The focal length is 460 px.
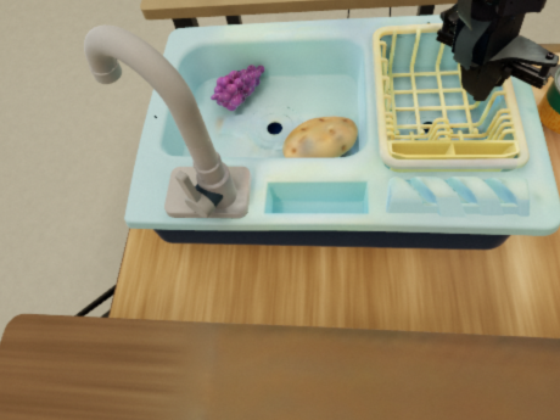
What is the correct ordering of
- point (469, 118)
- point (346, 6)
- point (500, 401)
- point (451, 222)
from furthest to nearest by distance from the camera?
point (346, 6), point (469, 118), point (451, 222), point (500, 401)

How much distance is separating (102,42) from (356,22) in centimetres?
32.5

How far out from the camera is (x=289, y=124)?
53.1cm

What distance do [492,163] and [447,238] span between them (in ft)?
0.252

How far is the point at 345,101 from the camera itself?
53.5cm

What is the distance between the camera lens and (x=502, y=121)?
43.0 centimetres

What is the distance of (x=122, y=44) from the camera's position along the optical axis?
0.269m

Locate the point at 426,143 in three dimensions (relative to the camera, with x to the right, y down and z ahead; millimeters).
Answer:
(135, -62, 422)

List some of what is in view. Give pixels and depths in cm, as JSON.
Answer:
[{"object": "purple grapes", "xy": [236, 94], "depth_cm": 51.9}, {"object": "gray faucet spout", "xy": [105, 46], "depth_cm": 27.5}, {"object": "yellow dish rack", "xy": [454, 157], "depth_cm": 41.3}]

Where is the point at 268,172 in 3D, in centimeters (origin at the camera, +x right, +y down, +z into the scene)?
(-1.1, -3.7, 43.3)

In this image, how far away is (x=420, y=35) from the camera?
497mm

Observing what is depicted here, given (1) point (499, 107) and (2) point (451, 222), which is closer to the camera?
(2) point (451, 222)

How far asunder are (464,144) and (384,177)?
79 mm

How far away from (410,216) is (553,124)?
240 millimetres

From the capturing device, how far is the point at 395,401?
1.069ft

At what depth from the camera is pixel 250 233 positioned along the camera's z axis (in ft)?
1.458

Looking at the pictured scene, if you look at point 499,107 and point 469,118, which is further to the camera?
point 469,118

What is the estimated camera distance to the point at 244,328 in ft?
1.173
